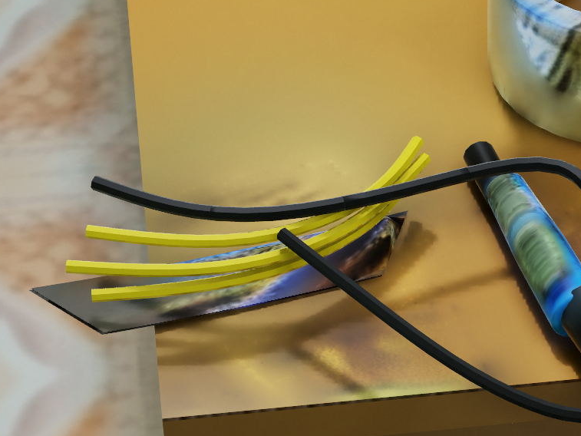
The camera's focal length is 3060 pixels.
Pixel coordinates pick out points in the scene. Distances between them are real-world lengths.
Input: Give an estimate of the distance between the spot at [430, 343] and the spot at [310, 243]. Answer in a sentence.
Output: It comes to 0.06 m.
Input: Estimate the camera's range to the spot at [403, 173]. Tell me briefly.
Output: Depth: 1.01 m.
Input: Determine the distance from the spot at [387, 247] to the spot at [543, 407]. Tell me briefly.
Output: ~0.10 m
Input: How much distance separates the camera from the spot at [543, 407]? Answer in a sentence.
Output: It's roughly 0.94 m from the lens.
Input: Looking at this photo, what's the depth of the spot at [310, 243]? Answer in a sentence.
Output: That's 0.99 m.
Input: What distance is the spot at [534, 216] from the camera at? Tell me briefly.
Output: About 1.01 m from the camera.
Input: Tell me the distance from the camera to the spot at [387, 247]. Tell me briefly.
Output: Roughly 1.02 m from the viewpoint.
